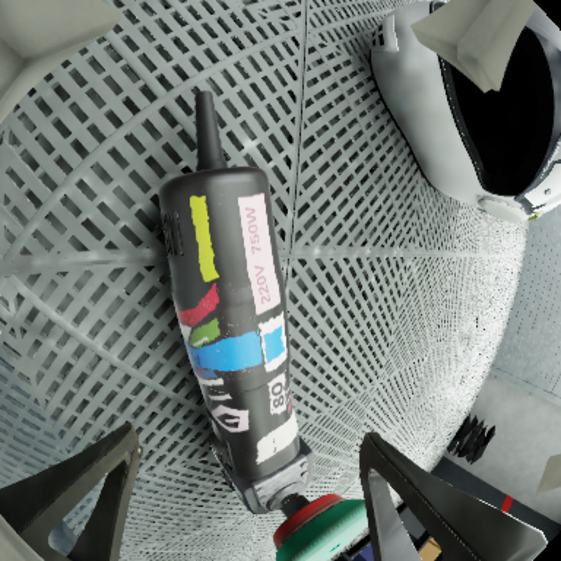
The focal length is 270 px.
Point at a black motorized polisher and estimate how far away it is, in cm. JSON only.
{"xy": [252, 418], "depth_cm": 14.6}
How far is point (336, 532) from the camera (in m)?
0.11
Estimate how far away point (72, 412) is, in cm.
14.5
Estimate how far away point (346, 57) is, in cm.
18.5
